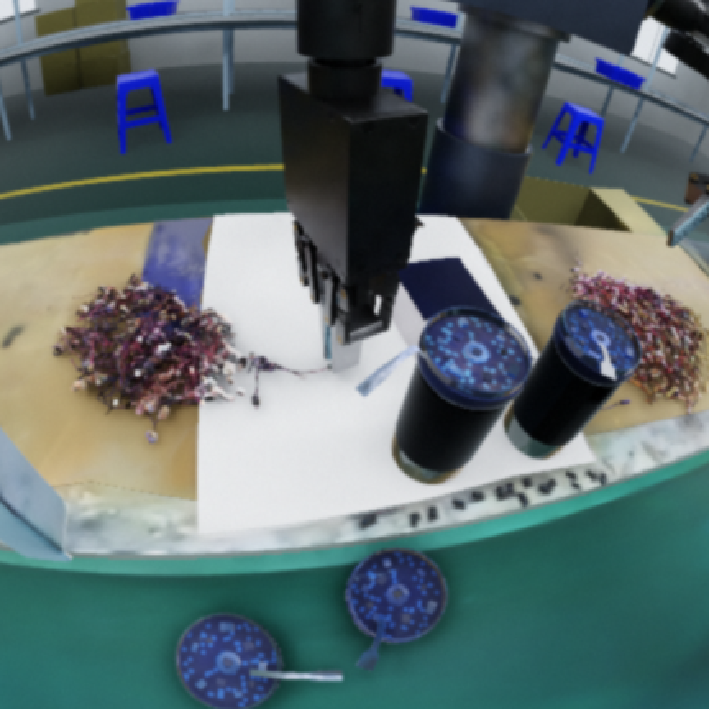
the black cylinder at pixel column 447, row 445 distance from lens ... 25.5cm
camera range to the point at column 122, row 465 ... 28.3cm
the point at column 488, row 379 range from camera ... 22.3cm
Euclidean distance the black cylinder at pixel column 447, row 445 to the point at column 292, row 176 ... 18.9cm
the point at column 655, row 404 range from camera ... 37.6cm
